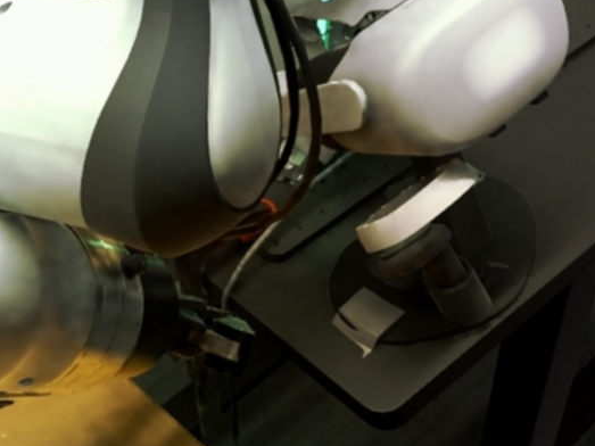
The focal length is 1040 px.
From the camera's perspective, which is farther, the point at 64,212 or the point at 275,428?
the point at 275,428

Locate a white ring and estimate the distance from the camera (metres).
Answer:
(412, 239), 0.714 metres

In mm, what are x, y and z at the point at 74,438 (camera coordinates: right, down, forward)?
(-148, 143, 687)

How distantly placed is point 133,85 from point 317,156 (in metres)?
0.112

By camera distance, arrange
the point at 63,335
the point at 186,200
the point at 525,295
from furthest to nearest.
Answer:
the point at 525,295, the point at 63,335, the point at 186,200

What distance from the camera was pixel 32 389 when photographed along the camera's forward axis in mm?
480

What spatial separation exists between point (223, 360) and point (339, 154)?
1.092 ft

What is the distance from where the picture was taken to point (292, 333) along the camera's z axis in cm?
76.7

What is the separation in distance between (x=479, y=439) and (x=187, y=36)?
1.423 metres

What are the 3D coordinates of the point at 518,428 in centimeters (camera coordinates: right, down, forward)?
(28.7, 26.7, 138.2)

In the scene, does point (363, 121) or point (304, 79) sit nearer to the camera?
point (304, 79)

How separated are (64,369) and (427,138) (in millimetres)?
283

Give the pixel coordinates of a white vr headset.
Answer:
(484, 35)

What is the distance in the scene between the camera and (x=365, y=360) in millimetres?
750

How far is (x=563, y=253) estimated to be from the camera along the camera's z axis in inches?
32.32

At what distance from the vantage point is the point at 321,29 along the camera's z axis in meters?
0.846

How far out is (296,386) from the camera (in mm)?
1766

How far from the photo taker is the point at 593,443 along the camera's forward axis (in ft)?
5.530

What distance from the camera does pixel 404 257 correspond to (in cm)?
70.8
